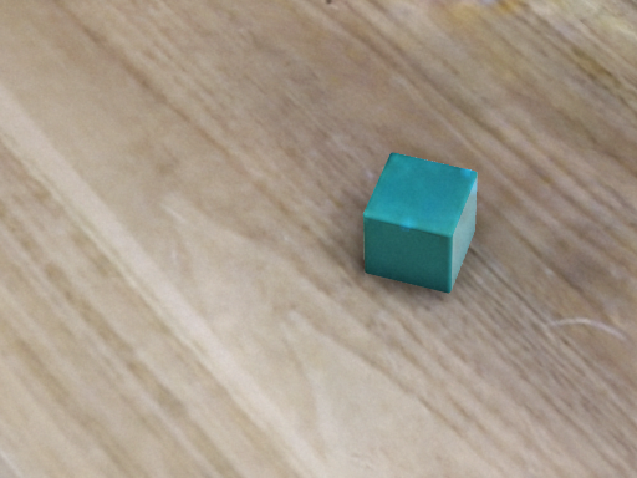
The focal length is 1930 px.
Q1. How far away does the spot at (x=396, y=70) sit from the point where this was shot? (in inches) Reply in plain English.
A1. The depth is 24.1 in.

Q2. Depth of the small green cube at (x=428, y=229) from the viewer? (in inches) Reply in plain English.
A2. 21.0 in from the camera.

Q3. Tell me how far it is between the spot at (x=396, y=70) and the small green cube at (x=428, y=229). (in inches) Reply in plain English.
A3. Somewhere around 3.7 in.

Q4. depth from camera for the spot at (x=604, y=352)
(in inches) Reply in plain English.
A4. Looks like 21.0 in.

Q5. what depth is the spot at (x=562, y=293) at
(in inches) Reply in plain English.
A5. Around 21.6 in.

